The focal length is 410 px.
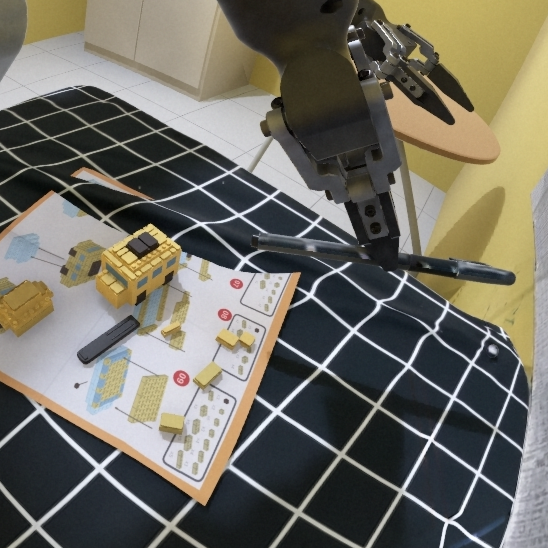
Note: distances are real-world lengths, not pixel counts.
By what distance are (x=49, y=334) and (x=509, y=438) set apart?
31.0 centimetres

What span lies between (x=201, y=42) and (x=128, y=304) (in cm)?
195.9

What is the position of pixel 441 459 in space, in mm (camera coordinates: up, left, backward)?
(-114, -105, -222)

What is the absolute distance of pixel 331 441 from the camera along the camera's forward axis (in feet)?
0.70

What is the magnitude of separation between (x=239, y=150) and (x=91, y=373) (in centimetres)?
171.0

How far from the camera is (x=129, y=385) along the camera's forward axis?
19.7 centimetres

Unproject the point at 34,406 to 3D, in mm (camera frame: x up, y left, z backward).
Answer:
(-67, 119, -173)

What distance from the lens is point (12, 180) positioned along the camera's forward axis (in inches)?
10.45

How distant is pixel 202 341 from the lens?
0.751ft

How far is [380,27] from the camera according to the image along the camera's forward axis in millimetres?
300

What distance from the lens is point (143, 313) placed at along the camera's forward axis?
229mm

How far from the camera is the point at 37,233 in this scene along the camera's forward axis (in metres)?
0.24

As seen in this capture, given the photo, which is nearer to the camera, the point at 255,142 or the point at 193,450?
the point at 193,450

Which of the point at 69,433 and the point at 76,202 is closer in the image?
the point at 69,433

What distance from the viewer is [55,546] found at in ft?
0.44

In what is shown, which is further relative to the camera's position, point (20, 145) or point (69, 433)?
point (20, 145)

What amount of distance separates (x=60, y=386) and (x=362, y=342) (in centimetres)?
18.7
